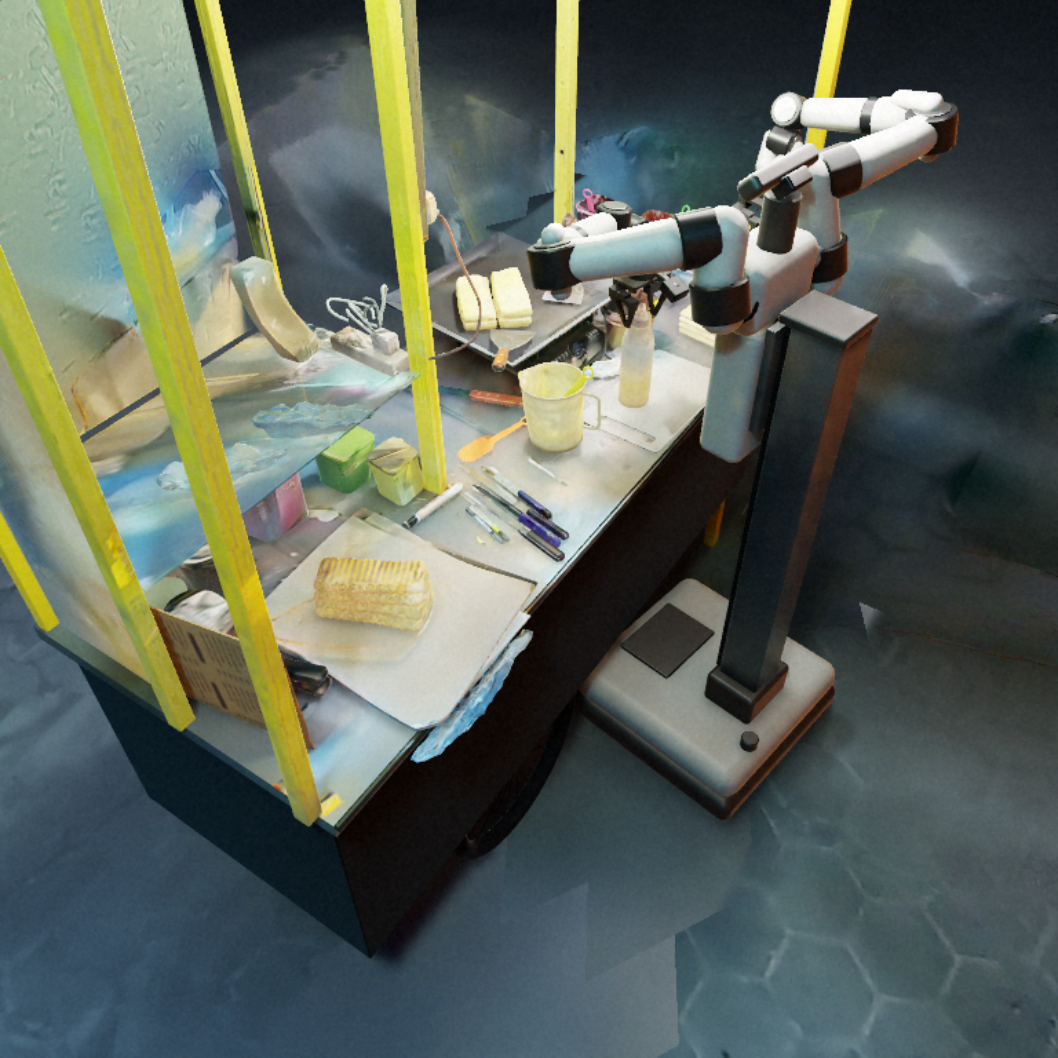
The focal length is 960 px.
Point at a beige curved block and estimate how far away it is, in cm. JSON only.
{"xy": [296, 342], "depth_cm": 168.0}
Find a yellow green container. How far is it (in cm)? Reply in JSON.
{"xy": [405, 481], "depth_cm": 182.6}
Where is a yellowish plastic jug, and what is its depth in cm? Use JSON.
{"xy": [564, 431], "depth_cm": 192.0}
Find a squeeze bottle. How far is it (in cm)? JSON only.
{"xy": [638, 367], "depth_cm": 198.5}
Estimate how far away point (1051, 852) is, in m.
2.230
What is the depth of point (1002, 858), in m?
2.218
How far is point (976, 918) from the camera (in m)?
2.120
